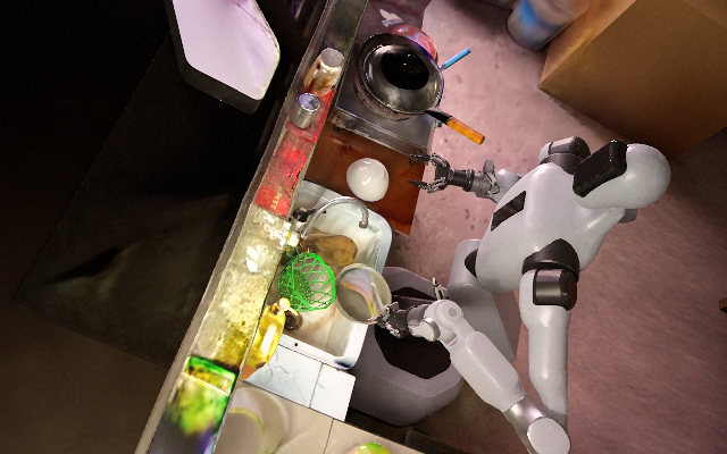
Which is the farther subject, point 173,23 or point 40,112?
point 173,23

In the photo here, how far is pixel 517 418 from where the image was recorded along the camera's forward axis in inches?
63.70

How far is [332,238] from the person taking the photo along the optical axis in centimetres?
224.6

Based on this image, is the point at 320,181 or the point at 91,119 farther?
the point at 320,181

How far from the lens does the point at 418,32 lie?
264.8 cm

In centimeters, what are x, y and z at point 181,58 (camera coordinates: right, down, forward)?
(-43.1, -39.9, 170.5)

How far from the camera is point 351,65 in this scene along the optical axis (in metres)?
2.341

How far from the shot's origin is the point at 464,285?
2064mm

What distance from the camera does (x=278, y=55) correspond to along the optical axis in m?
1.784

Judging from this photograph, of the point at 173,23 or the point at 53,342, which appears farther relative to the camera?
the point at 173,23

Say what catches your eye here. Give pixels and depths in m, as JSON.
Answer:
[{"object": "white bowl", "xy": [360, 171], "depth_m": 2.233}, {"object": "steel canister", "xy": [301, 110], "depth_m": 1.756}, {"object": "green plastic basket", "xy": [286, 295], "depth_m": 1.808}, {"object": "wok lid", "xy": [399, 69], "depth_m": 2.249}]

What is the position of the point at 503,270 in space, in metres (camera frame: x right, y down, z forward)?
(0.360, 0.112, 1.851)

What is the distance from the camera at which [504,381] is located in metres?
1.625

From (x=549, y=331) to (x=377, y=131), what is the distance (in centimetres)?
92.5

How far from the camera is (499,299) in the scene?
214.7cm

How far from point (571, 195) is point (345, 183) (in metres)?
0.747

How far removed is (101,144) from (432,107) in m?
1.061

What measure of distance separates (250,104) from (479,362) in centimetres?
80.7
